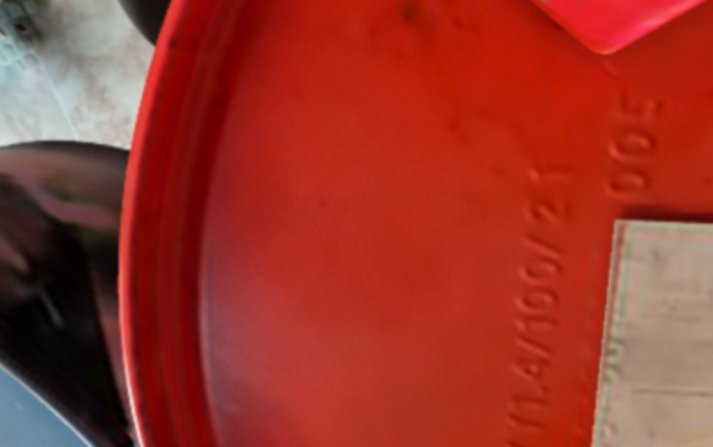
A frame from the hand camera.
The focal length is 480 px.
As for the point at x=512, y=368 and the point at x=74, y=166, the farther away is the point at x=74, y=166.
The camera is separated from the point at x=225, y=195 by 0.196 m.
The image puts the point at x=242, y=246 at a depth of 0.197 m.
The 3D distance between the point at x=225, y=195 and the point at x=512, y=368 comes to 0.131 m.
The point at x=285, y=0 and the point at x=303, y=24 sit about 0.009 m from each other.
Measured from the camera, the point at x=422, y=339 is 0.189 m away.
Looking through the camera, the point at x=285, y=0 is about 0.180 m away.
